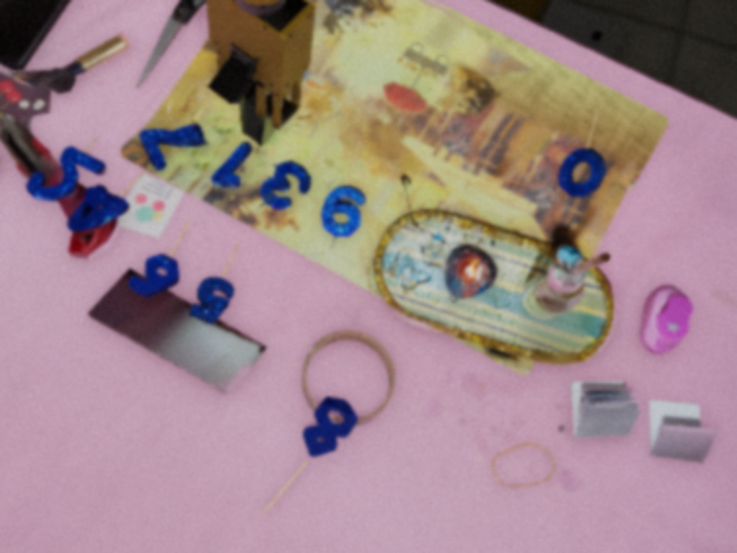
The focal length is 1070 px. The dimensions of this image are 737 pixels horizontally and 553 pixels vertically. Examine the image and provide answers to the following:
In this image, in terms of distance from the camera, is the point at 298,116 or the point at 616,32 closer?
the point at 298,116

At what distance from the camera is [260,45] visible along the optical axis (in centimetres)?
85.3

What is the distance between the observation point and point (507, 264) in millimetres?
1070

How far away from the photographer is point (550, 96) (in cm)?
113.4

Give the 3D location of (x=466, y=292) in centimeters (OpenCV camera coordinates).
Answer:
(9.4, 1.5, 104.2)

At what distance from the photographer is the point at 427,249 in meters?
1.068

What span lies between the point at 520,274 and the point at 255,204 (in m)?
0.275

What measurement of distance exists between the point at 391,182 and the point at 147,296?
10.75 inches

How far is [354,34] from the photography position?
44.77 inches

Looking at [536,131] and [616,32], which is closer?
[536,131]

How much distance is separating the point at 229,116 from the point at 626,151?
41.6 cm

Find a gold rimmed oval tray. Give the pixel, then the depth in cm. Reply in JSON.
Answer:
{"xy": [503, 321], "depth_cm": 105.4}

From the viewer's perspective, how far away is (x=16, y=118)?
3.541 ft

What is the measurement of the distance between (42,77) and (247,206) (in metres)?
0.260

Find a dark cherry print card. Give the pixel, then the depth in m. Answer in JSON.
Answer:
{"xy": [20, 86], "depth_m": 1.088}

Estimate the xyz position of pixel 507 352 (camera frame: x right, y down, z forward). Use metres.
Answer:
(0.133, 0.073, 1.043)

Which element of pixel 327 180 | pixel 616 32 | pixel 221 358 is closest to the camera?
pixel 221 358

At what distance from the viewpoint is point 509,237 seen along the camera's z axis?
1072mm

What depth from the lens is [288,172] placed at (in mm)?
1082
